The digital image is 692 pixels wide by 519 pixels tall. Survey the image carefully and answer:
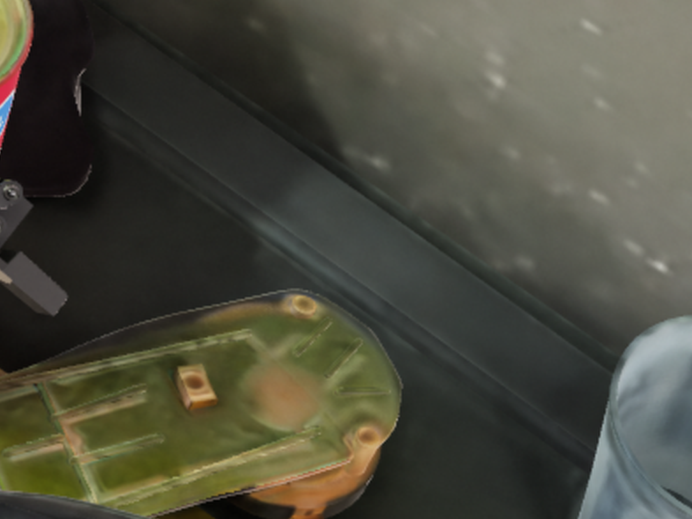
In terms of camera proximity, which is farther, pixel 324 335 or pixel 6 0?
pixel 324 335

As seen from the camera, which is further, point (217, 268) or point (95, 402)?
point (217, 268)

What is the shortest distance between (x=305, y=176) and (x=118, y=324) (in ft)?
0.379

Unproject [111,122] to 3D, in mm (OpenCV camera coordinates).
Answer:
(-100, -59, 1098)

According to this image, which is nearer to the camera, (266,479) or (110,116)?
(266,479)

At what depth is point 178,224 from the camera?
3.538 ft

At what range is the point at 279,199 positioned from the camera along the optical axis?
1084mm

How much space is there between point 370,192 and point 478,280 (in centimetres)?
7.0

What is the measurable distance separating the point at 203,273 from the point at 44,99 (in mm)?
99

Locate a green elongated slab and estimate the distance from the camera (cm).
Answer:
[162, 416], 96.0 cm

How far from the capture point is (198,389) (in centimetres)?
96.6

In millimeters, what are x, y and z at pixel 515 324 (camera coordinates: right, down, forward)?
(71, 27, 1077)

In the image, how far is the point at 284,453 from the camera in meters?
0.962

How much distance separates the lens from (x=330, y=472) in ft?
3.211

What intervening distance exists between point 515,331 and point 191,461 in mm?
185

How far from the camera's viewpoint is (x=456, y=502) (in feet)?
3.352

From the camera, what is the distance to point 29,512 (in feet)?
2.591

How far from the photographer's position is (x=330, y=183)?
1099mm
